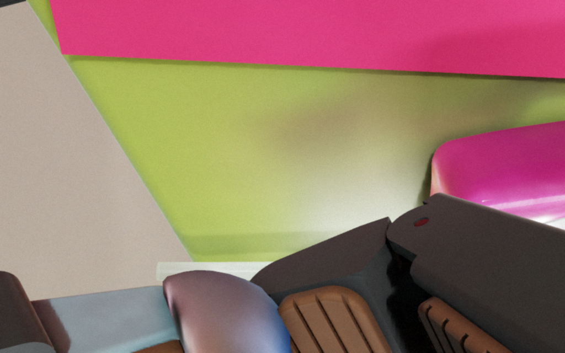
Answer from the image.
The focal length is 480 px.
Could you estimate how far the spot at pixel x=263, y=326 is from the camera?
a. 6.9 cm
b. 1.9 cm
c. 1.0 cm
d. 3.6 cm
a
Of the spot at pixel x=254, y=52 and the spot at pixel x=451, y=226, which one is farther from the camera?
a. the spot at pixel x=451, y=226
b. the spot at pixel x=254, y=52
b
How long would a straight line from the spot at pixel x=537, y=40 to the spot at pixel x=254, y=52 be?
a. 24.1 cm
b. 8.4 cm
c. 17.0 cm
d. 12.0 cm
b
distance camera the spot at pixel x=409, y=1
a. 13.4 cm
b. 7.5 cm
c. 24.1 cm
a
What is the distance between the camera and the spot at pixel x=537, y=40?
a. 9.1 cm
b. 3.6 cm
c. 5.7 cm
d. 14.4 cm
d
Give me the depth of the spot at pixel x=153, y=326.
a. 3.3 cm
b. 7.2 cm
b
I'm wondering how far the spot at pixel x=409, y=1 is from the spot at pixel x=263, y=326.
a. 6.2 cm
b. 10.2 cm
b
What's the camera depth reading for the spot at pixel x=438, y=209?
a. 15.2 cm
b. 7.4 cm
b
